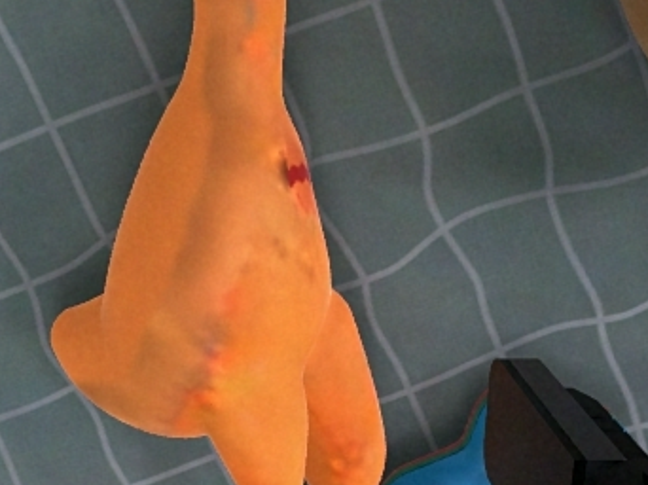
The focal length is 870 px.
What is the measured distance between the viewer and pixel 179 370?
0.262 meters

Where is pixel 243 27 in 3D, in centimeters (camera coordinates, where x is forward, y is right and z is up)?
(25.6, -2.4, 6.3)

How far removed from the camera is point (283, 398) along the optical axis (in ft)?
0.893

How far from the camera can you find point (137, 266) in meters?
0.262

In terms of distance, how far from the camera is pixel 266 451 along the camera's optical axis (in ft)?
0.893

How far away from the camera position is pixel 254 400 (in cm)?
26.8

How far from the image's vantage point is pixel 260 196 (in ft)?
0.847

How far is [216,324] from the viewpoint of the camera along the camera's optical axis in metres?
0.256

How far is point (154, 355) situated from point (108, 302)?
1.03 inches

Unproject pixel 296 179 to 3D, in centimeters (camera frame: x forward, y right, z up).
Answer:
(26.9, -0.9, 2.0)

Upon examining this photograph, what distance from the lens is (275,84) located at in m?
0.268

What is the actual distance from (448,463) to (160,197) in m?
0.154
